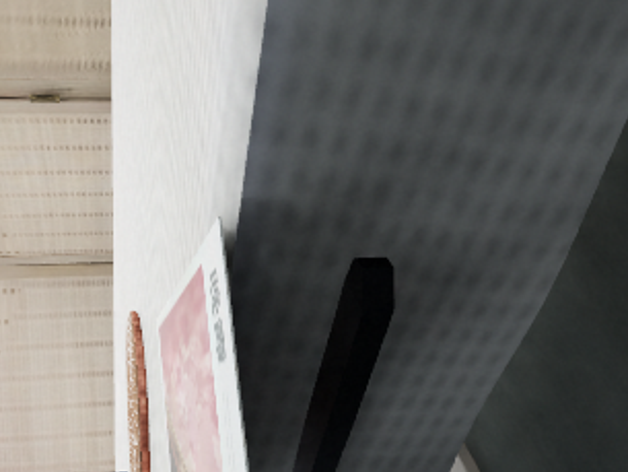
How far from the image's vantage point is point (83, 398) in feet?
4.860

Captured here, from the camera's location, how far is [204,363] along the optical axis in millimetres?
193

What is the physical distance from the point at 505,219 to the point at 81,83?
3.203 ft

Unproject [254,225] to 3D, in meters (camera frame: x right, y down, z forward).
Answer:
(-0.016, -0.002, 0.179)

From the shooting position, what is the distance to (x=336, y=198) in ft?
0.596

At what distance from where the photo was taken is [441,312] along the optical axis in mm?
218

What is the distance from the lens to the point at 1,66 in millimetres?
1016

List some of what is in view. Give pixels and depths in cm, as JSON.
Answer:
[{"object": "brown round woven coaster", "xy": [136, 363], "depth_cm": 42.6}]

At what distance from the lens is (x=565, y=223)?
8.25 inches

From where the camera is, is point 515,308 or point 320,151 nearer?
point 320,151

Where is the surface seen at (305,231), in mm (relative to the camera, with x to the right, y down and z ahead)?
(-3, -1, 185)

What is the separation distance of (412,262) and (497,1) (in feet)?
0.235

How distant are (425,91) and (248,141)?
43 millimetres

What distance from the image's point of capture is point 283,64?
0.155m

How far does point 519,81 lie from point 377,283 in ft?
0.199

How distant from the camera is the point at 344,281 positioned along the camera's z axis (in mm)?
199
